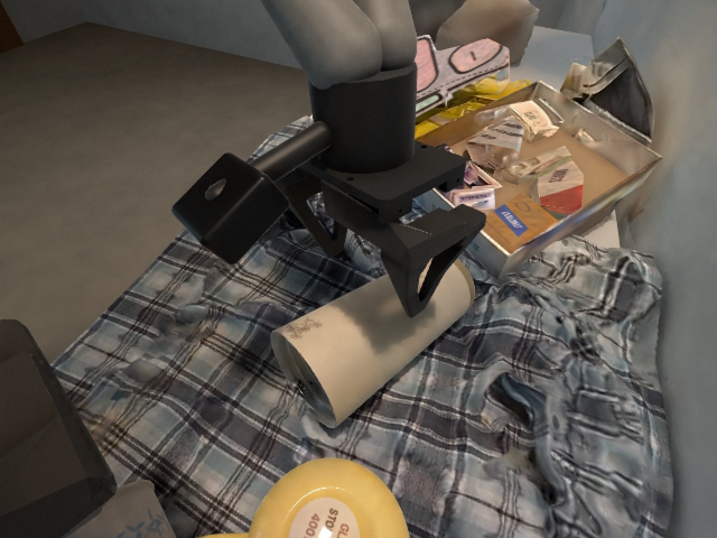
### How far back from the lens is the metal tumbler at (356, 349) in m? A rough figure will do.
0.27 m

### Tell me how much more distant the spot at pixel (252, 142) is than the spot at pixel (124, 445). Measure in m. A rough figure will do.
1.63 m

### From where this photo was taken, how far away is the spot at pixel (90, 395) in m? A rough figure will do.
0.30 m

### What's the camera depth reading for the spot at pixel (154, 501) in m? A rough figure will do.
0.22 m

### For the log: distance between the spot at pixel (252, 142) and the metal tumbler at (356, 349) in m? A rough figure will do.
1.87 m

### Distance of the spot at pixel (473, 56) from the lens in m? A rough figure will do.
0.54 m

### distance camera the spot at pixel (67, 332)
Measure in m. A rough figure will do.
1.16 m

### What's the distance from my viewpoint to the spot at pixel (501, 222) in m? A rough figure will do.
0.39 m

